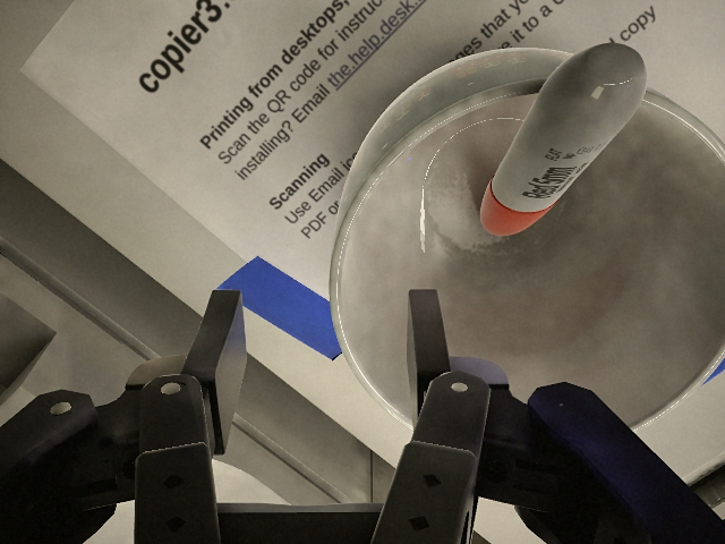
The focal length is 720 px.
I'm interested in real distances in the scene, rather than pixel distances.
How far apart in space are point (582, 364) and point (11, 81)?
0.23m

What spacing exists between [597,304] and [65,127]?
212 millimetres

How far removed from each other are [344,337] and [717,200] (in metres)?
0.11

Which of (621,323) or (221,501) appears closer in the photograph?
(621,323)

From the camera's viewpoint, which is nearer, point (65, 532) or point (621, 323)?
point (65, 532)

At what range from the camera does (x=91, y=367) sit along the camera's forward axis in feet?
0.89

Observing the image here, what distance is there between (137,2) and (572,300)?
19.3cm

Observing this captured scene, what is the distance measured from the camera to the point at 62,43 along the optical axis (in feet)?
0.85

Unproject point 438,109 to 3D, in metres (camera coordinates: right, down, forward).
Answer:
(0.019, -0.041, 0.182)

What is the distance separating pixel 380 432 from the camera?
1.109ft

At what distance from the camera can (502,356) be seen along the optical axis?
0.27m

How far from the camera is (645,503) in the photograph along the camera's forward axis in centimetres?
11.1

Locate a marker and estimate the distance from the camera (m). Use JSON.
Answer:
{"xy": [580, 105], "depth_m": 0.149}

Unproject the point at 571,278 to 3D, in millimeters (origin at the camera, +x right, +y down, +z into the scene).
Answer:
(81, 2, 280)

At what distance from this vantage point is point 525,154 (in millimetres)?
184

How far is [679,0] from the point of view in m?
0.25

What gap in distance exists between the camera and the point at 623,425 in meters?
0.13

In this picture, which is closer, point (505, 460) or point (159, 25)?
point (505, 460)
